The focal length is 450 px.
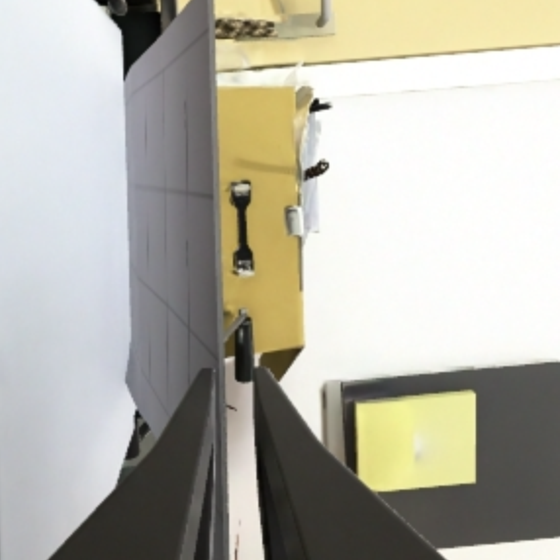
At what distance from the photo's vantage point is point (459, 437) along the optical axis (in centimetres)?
102.2

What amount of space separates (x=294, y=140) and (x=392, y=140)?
1.112ft

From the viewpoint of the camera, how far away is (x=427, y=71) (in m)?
0.83

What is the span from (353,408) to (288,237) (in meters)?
0.47

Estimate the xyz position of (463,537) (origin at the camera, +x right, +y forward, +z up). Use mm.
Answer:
(376, 1115, -521)

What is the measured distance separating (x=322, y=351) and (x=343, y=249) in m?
0.22

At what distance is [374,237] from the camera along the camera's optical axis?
3.107 ft

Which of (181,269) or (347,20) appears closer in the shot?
(181,269)

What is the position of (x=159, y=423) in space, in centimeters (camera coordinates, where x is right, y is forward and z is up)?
(-6.9, 26.3, -7.7)

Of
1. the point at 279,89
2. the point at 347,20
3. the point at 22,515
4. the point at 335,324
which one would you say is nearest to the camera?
the point at 22,515

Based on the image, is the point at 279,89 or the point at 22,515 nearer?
the point at 22,515

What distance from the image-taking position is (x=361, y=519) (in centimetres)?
5.9

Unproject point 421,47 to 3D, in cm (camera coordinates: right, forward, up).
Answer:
(26.5, 80.4, 44.0)

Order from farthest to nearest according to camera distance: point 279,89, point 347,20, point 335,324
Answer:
point 335,324, point 347,20, point 279,89

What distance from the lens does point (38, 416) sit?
0.18 meters

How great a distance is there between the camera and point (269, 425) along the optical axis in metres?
0.08

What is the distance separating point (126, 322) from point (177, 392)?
14.6cm

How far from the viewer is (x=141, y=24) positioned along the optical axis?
31.6 centimetres

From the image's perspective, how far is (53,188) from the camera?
7.43 inches

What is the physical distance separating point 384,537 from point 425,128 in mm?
947

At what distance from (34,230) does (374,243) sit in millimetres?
835

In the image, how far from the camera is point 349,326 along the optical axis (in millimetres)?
995
